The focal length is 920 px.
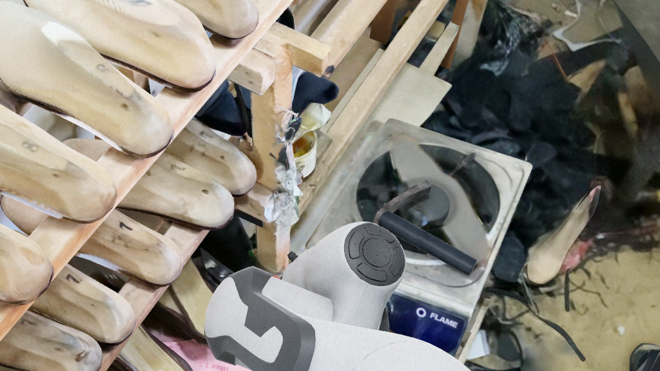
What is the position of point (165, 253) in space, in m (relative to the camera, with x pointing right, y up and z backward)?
(-0.186, -0.077, -1.040)

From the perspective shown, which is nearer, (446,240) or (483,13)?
(446,240)

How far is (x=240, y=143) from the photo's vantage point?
1.21 meters

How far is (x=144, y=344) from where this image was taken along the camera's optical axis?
1.25 m

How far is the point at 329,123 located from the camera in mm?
1875

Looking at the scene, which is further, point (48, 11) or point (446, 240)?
point (446, 240)

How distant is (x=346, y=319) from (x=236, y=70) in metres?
0.30

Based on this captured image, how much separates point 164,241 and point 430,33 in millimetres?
1191

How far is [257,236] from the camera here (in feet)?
4.37

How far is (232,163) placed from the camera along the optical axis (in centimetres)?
112.1

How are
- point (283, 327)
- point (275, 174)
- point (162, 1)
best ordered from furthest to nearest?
point (275, 174), point (162, 1), point (283, 327)

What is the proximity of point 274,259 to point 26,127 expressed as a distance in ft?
1.91

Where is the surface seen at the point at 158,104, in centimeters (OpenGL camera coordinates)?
(-16.2, 7.6, -86.9)

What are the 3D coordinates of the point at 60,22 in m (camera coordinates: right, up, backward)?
(-0.273, 0.165, -0.936)

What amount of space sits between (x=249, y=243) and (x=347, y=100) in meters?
0.60

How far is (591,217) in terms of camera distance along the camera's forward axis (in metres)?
1.95

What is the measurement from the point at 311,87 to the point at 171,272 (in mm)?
323

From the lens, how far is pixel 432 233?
4.789 ft

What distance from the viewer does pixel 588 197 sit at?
196.9cm

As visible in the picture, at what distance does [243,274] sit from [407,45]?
87.3 centimetres

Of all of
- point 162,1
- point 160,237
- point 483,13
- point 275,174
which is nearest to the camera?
point 162,1

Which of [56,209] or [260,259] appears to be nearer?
[56,209]

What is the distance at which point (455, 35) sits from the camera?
2088 millimetres
